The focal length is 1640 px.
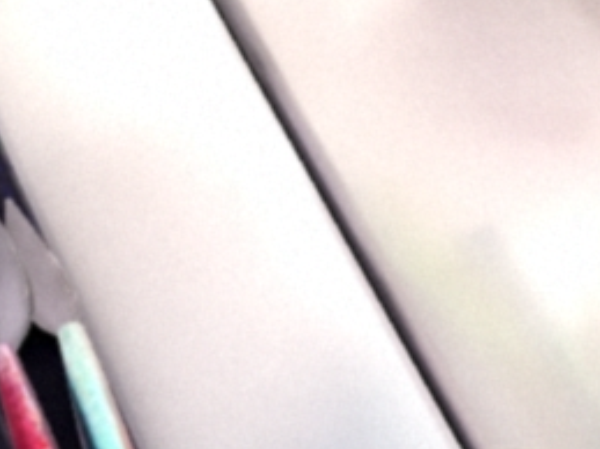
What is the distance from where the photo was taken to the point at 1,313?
1.108 feet

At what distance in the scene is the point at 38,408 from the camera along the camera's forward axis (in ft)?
1.069

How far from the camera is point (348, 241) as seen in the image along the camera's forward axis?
0.357m

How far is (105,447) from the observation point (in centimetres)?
31.9

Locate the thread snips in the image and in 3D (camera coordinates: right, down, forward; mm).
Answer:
[15, 276], at (-60, 11, 342)
